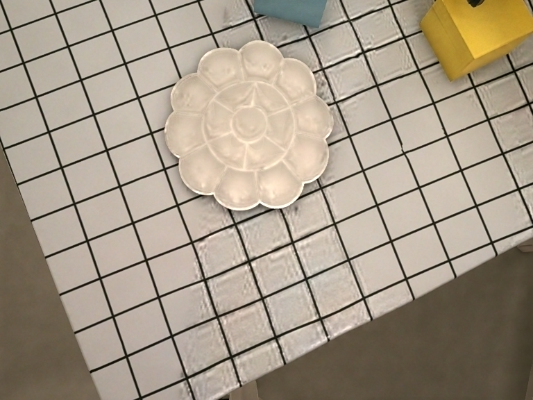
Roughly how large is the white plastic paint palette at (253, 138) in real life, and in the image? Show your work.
True size ≈ 17.8 cm
Edges: (210, 50), (286, 206)
Size in pixels = √((286 - 210)² + (206 - 50)²) = 174 px
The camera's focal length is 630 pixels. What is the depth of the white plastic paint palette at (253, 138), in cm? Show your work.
Distance from the camera = focal length · true size / size in pixels = 630 · 17.8 / 174 = 64.4 cm
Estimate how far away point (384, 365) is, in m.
1.344
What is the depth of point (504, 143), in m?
0.659
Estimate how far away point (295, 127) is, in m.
0.637
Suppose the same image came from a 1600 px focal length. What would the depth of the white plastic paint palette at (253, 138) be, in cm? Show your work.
Distance from the camera = focal length · true size / size in pixels = 1600 · 17.8 / 174 = 163.7 cm
